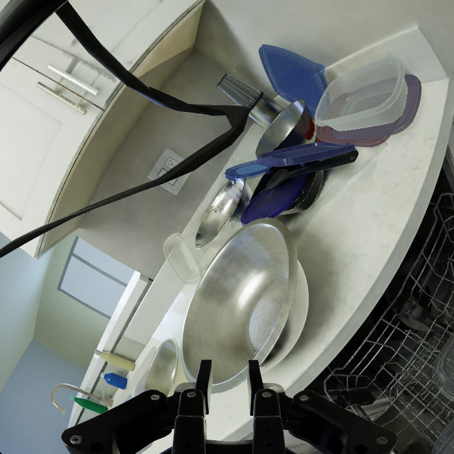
the black container @ (302, 198) along-axis distance ahead of gripper:
0.252 m
forward distance from the jaw tips along the gripper's pointing direction to the blue lid @ (304, 151):
0.277 m
the silver bowl @ (248, 273) approach depth from the jaw tips:
0.308 m
the black container @ (302, 198) left-right offset relative to the gripper:
right 0.131 m
the surface at (304, 380) relative offset (hand frame):
right 0.102 m / down 0.109 m / forward 0.124 m
fingertip-to-surface at (300, 262) distance:
0.273 m
the silver bowl @ (248, 273) L/R of the gripper:
right
